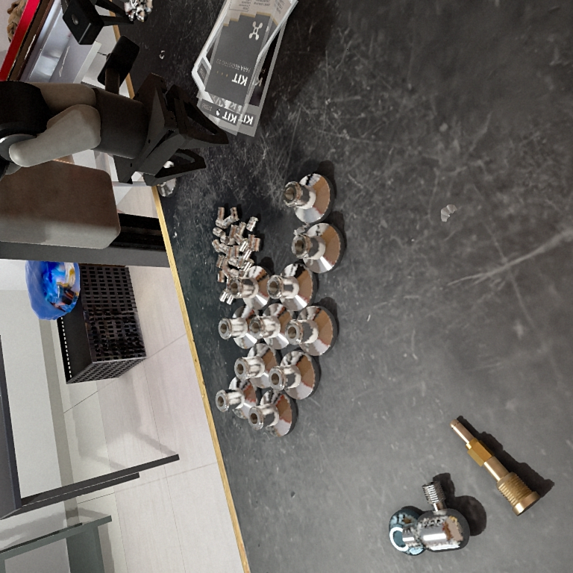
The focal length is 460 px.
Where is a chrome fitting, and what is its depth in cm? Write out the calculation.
Location: (318, 198)
Edges: (294, 211), (329, 180)
Size in pixels = √((329 − 294)² + (211 − 180)²) = 47 px
Physical size ≈ 5.6 cm
Distance = focal length × physical size / size in pixels = 460 × 5.6 / 47 = 54.8 cm
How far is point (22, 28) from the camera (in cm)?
144.4
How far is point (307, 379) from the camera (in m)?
0.53
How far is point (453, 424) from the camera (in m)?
0.41
